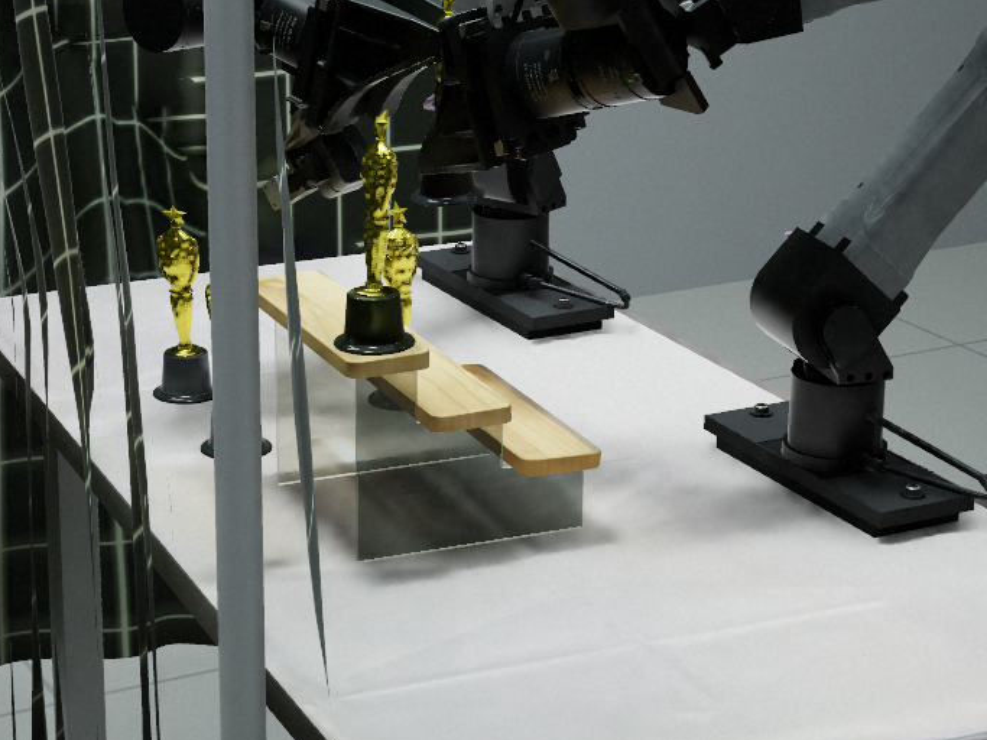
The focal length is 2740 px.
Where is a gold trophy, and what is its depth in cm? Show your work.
Location: (447, 182)
Edge pixels: (419, 189), (483, 189)
Apparent size = 483 - 419 = 64 px
True size ≈ 4.4 cm
Depth = focal length × true size / apparent size = 2740 × 4.4 / 64 = 188.4 cm
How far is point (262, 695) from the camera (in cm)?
116.9
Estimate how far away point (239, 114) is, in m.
1.09
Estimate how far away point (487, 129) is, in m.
1.76
